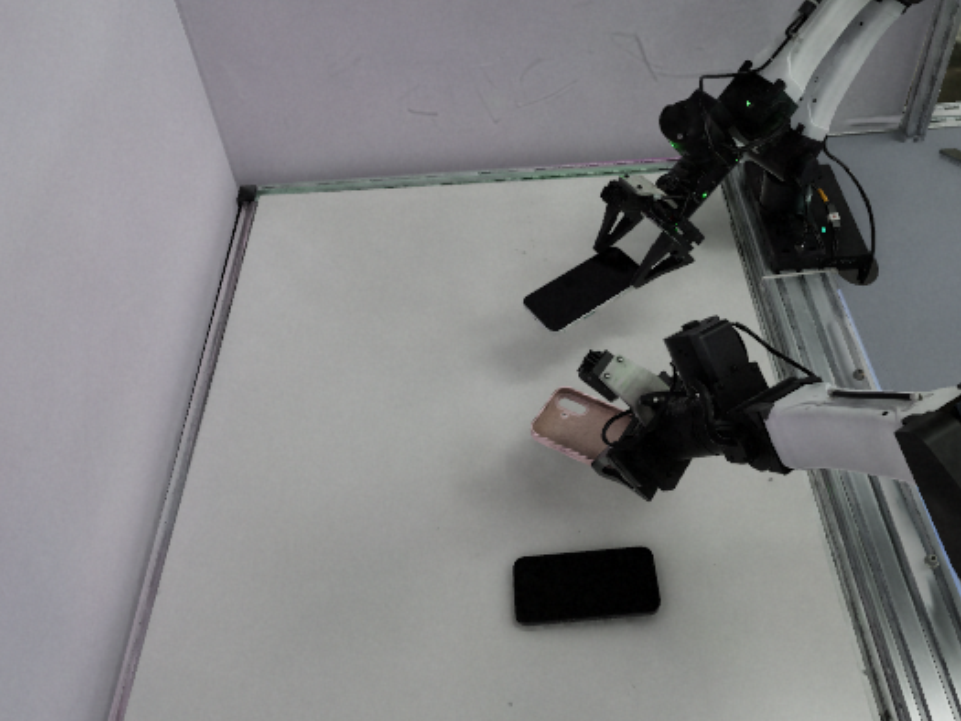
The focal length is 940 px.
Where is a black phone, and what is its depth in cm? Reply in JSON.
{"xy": [615, 277], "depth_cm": 114.8}
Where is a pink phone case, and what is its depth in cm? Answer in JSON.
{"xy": [555, 430], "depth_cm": 104.5}
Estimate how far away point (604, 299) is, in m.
1.12
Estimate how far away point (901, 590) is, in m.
0.94
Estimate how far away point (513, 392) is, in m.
1.16
